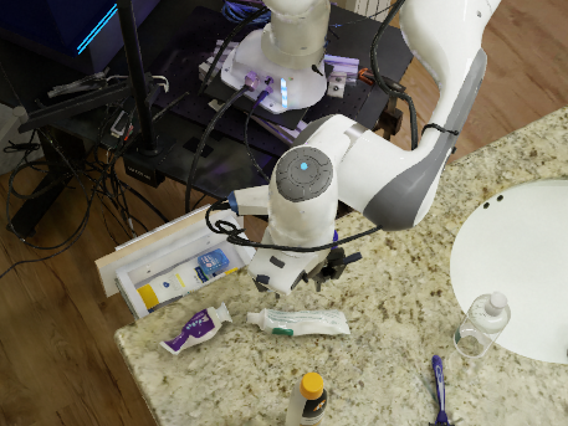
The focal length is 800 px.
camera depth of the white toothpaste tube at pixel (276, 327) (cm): 129
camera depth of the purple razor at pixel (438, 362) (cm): 130
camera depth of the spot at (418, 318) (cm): 134
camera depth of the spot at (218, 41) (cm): 174
